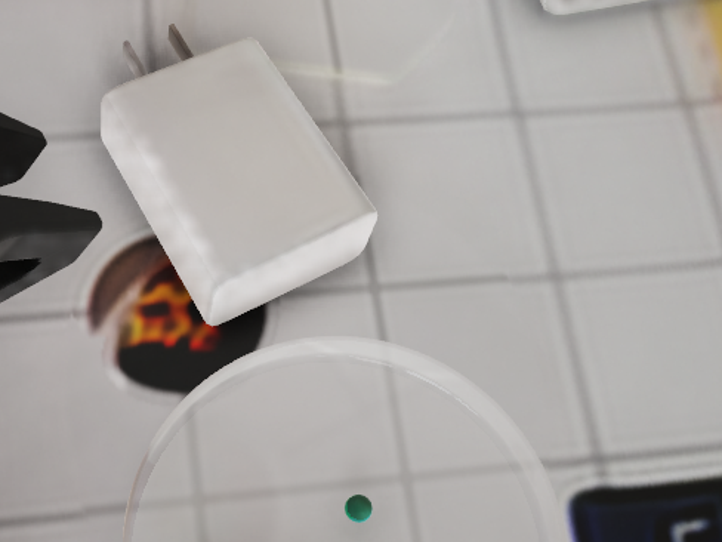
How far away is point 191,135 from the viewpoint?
0.30m

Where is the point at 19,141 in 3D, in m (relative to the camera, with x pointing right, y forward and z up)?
(-0.070, 0.264, 0.026)

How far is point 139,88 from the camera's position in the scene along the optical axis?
1.013ft

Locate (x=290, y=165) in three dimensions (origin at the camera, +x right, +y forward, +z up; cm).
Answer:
(-1.7, 30.6, 2.5)

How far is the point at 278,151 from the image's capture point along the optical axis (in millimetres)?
307

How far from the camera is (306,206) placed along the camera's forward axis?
30.2 cm

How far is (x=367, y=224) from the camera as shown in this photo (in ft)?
1.01

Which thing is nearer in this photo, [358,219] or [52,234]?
[52,234]

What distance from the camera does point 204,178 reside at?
30.1 centimetres

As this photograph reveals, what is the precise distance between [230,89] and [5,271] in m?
0.08

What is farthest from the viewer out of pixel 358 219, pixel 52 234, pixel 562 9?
pixel 562 9

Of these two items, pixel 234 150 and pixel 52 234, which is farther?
pixel 234 150

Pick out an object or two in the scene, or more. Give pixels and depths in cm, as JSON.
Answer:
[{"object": "white charger plug", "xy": [225, 194], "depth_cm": 30.0}]

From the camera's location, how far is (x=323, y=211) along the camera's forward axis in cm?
30.3

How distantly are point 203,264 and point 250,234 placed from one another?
13 mm

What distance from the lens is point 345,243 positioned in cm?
31.2

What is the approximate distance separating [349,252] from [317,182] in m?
0.02
